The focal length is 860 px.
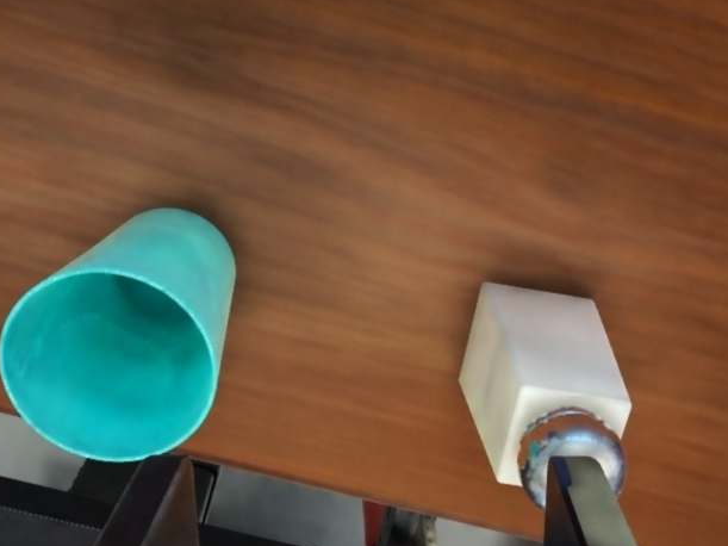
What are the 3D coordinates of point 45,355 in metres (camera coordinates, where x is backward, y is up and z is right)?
(-0.214, -0.020, -0.078)

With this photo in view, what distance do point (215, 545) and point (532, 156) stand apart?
0.214m

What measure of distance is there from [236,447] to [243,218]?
0.078 m

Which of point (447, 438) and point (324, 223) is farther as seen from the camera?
point (447, 438)

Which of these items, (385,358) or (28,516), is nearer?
(385,358)

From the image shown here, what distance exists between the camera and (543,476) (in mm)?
194

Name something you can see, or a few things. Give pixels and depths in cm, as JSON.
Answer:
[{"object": "white shaker", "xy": [524, 414], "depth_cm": 20.9}, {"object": "teal cup", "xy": [163, 273], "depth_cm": 19.6}]

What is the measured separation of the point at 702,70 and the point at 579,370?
0.092 m

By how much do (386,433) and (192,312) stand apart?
0.353ft

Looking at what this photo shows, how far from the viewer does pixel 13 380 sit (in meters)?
0.200

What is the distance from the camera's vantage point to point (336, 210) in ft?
0.827

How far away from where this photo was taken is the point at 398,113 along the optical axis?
242mm

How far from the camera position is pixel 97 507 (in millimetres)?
359

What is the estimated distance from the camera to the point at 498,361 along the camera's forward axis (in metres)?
0.229

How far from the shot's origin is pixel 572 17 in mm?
232

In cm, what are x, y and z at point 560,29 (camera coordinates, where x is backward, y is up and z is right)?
(-23.3, 6.7, 5.4)

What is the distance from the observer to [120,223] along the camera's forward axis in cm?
25.4

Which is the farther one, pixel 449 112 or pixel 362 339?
pixel 362 339
